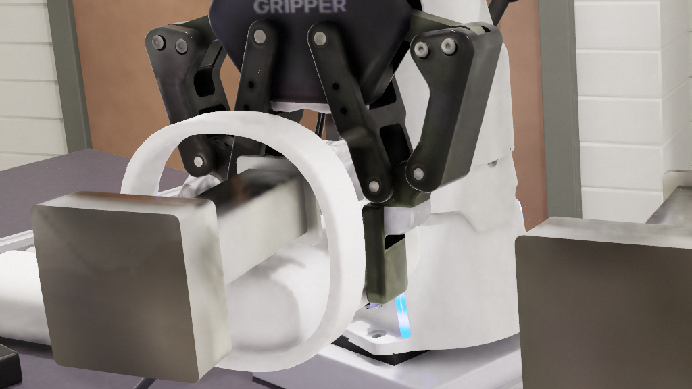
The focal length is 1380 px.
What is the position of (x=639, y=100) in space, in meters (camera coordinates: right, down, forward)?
(0.448, -0.143, 2.111)

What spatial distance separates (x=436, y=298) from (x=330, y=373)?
0.112 metres

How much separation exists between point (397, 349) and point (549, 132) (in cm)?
114.8

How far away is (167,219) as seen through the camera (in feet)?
1.278

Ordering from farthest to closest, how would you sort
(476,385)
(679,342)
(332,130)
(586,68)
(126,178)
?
(586,68)
(332,130)
(476,385)
(126,178)
(679,342)

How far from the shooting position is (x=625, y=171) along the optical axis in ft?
7.067

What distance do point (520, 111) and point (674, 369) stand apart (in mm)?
1881

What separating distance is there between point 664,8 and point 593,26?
0.109 metres

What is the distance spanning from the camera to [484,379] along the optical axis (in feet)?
3.498

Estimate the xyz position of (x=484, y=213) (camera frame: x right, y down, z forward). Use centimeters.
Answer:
(10.7, 1.5, 106.2)

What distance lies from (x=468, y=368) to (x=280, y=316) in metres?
0.608

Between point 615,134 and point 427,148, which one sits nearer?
point 427,148

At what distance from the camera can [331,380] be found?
111.3 centimetres

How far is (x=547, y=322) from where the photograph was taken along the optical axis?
1.129 feet

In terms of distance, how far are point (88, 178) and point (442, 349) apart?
93.6 centimetres

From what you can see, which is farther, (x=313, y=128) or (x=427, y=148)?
(x=313, y=128)

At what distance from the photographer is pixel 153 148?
0.469 meters

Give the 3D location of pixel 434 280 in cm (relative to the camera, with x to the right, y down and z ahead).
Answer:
(6.8, 6.6, 106.7)

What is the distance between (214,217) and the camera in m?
0.405

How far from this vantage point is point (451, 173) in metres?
0.491

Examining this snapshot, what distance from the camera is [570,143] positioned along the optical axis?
215.6cm

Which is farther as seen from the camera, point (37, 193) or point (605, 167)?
point (605, 167)

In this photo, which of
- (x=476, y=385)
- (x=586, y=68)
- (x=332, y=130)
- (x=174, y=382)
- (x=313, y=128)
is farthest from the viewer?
(x=313, y=128)
